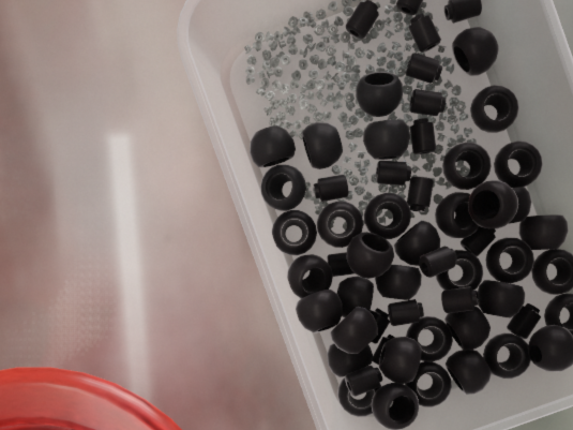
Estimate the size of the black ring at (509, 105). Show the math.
Real span ≈ 1.7 cm
Edge pixels: (478, 92), (510, 124)
Span in the image = √((510 − 478)² + (124 − 92)²) = 45 px
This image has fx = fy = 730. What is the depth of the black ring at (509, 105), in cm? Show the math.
Distance from the camera = focal length × real span / span in the image = 730 × 1.7 / 45 = 27.6 cm
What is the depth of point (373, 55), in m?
0.29
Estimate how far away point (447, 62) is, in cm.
29.0
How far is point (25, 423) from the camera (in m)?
0.20
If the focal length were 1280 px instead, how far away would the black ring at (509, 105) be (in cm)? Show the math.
Distance from the camera = focal length × real span / span in the image = 1280 × 1.7 / 45 = 48.4 cm
